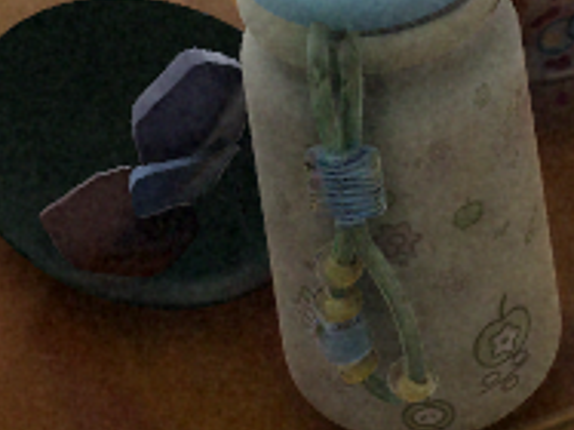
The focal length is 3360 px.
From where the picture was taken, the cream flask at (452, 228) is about 919 millimetres away.
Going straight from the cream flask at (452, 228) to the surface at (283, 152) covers 51 millimetres.
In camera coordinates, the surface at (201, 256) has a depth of 1047 millimetres.
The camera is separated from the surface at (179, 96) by 981 millimetres.
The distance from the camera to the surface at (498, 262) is 936 millimetres.
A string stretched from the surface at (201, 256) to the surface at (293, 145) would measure 145 millimetres.
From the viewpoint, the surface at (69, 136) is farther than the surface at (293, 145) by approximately 191 millimetres.
